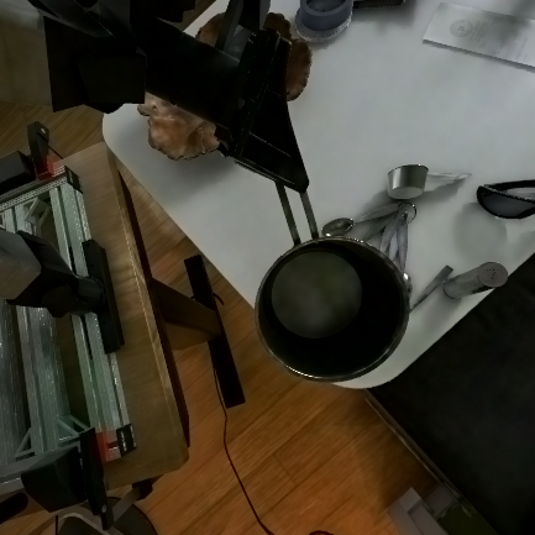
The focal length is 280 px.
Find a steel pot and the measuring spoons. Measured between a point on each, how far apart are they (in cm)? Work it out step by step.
Steel pot: at (347, 311), depth: about 41.8 cm
Measuring spoons: at (394, 235), depth: about 44.1 cm
Gap across the image: about 14.4 cm
Depth gap = 44.1 - 41.8 = 2.3 cm
Straight-line distance = sqrt(gap across the image^2 + depth gap^2) = sqrt(14.4^2 + 2.3^2) = 14.6 cm
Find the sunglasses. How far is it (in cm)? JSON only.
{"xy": [489, 197], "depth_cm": 40.8}
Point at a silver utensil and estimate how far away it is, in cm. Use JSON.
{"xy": [400, 183], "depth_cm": 41.4}
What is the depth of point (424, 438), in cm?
58.2
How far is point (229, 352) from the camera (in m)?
1.06
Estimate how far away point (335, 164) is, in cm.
48.2
